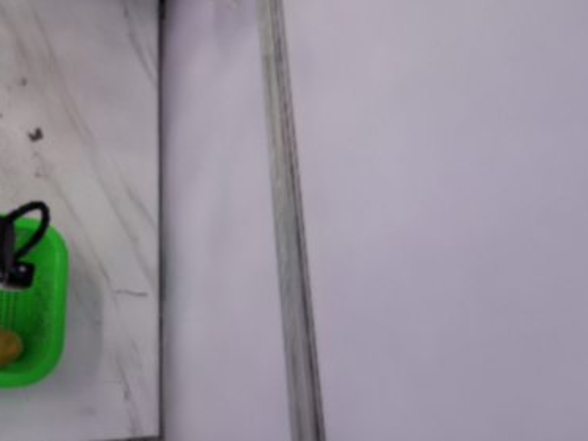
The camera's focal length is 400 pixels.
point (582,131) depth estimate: 377 millimeters
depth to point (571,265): 361 millimeters
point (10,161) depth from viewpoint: 651 millimeters
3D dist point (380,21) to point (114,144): 568 millimeters
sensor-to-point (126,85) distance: 901 millimeters
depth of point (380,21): 542 millimeters
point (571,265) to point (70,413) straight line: 685 millimeters
